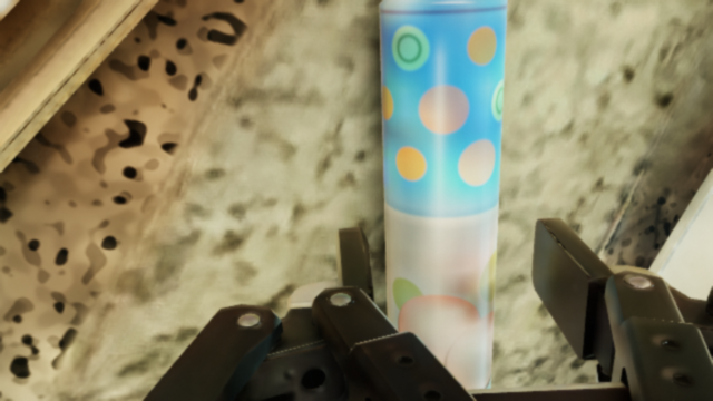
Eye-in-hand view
<question>Point column 568, row 324 — depth? Report lengths in centimetres. Use a full sentence.</question>
<answer>Measured from the camera, point column 568, row 324 is 14.6 centimetres away.</answer>
<question>Which of the two, point column 705, row 97 or point column 2, row 207, is further from the camera? Use a full sentence.</question>
<answer>For point column 705, row 97 versus point column 2, row 207, the deeper object is point column 705, row 97.</answer>
<question>what is distance of point column 653, row 80 to the camera
Report lengths in centimetres. Use a full sentence.</question>
<answer>The picture puts point column 653, row 80 at a depth of 21.5 centimetres.</answer>
